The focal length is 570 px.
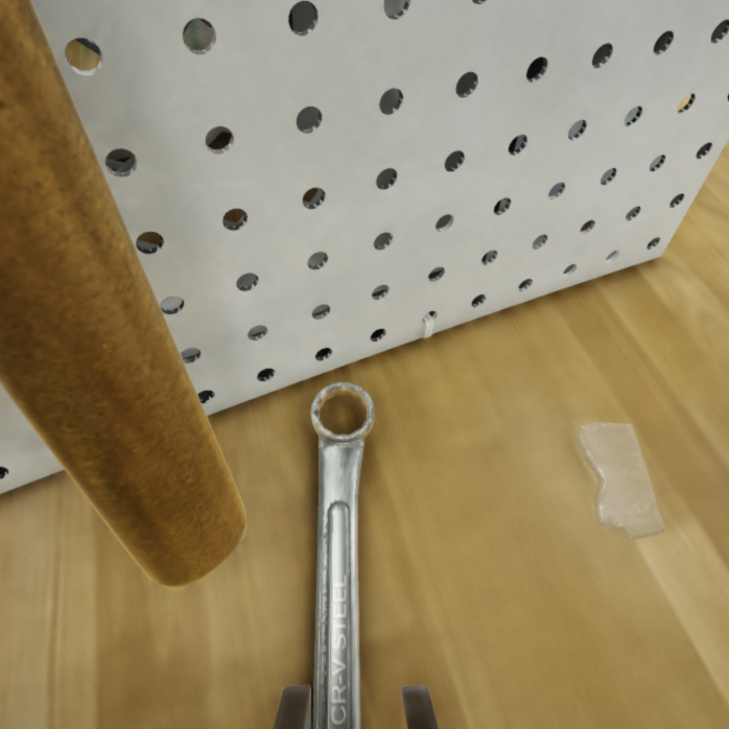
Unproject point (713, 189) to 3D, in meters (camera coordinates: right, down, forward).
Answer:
(0.207, -0.104, 0.338)

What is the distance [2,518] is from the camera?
0.20 metres

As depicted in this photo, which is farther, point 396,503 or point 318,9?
point 396,503

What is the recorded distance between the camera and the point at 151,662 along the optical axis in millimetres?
179

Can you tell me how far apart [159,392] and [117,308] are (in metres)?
0.02

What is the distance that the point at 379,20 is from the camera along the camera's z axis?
0.14 m

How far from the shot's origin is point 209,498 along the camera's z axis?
0.417 feet

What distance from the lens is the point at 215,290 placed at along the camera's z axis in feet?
0.61

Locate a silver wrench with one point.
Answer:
(343, 519)

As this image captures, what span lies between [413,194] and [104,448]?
0.13 m

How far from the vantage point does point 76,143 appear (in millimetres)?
74

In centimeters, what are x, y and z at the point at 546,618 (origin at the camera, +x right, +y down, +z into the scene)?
(6.1, 8.6, 19.0)

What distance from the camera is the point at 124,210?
15.1 centimetres

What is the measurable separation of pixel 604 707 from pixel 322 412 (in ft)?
0.46

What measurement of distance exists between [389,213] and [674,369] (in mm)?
154

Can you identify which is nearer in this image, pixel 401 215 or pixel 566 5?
pixel 566 5

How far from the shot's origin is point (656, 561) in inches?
8.00

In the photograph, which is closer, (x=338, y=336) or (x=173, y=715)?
(x=173, y=715)
